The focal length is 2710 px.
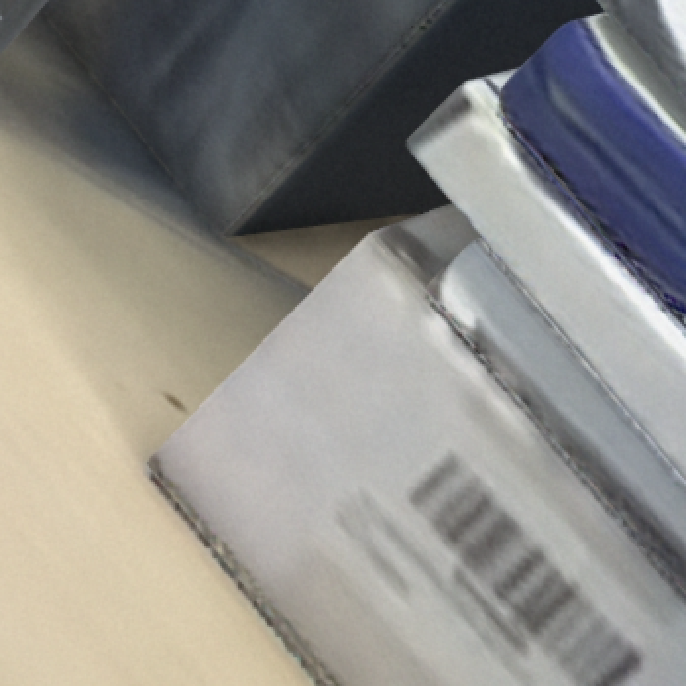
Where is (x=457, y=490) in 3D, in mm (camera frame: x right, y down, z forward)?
(16, 20, 371)

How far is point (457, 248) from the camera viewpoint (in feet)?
1.272

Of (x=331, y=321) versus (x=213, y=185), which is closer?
(x=331, y=321)

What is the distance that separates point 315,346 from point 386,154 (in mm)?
108

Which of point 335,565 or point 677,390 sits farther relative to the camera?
point 335,565

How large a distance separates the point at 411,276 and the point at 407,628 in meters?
0.049

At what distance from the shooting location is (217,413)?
0.386 m

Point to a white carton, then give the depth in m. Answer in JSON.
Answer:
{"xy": [470, 655], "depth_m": 0.374}

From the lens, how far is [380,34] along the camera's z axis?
0.439 meters

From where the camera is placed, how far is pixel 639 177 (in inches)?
13.92

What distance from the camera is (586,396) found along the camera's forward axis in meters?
0.362

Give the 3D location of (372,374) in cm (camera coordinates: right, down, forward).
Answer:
(0.4, 0.4, 37.4)

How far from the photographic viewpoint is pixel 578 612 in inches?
14.42

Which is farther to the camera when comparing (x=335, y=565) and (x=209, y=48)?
(x=209, y=48)

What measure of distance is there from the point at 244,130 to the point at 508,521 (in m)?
0.111

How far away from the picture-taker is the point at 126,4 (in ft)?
1.514

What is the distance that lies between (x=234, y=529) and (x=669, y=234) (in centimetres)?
7.9

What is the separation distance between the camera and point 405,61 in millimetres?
445

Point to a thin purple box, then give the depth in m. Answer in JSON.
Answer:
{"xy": [665, 154], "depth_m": 0.352}
